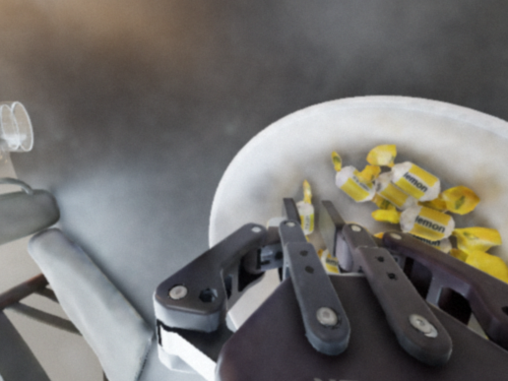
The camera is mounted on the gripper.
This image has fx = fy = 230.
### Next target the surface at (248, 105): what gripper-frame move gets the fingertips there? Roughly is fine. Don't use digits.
Left: four centimetres / up: seven centimetres / forward: five centimetres.

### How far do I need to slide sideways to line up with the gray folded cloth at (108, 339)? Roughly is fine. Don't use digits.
Left: twenty-eight centimetres.

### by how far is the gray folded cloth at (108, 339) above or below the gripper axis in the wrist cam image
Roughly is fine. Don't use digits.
Down: twenty-nine centimetres.

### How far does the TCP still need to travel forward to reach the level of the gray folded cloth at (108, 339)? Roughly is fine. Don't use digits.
Thirteen centimetres.

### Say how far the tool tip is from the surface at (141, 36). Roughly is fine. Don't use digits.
Twenty-five centimetres.

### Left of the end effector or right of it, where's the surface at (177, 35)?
Left.

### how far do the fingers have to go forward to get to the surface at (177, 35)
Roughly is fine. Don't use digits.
Nine centimetres.

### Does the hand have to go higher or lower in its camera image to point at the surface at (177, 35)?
Up.

